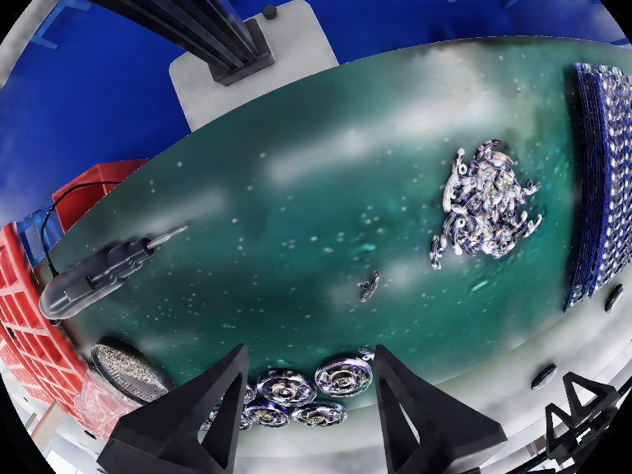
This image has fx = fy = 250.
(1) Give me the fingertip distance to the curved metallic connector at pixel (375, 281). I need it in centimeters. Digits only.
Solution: 7
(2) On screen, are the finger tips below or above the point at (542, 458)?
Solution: above
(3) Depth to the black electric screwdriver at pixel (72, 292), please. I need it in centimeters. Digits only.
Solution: 13
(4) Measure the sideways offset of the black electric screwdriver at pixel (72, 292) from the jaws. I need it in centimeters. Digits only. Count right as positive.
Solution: -19
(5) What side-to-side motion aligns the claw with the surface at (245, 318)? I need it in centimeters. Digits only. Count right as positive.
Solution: -5
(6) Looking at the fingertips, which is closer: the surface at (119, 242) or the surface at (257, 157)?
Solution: surface at (257, 157)
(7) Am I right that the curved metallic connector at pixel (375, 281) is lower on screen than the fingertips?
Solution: no
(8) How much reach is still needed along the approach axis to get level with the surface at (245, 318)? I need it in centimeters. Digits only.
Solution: 6
